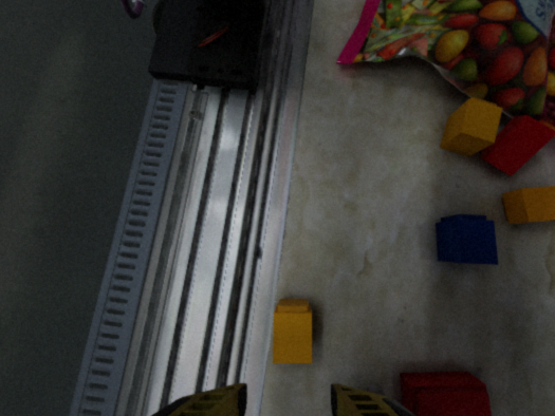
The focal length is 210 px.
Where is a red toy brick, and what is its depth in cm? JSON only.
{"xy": [424, 396], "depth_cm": 17.3}
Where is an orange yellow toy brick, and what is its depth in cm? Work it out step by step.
Location: (533, 204)
Edges: (547, 186), (550, 220)
Span in pixels = sqrt((550 - 547)^2 + (220 - 186)^2) = 34 px
Actual span ≈ 3.2 cm
Depth = focal length * actual span / span in pixels = 210 * 3.2 / 34 = 19.8 cm
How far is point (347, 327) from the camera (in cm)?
20.4
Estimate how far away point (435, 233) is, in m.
0.217
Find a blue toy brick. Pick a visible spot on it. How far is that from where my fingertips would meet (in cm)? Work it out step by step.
Where the fingertips would meet: at (288, 392), depth ≈ 12.9 cm
Blue toy brick: at (464, 246), depth ≈ 18.4 cm
Forward = object depth - fingertip depth = 18.4 - 12.9 = 5.5 cm
Right of the fingertips ≈ 15.0 cm
Down from the fingertips ≈ -8.1 cm
Distance = sqrt(forward^2 + right^2 + down^2) = sqrt(5.5^2 + 15.0^2 + (-8.1)^2) = 17.9 cm
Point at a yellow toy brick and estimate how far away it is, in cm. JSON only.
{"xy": [474, 116], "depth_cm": 20.2}
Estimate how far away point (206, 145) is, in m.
0.234
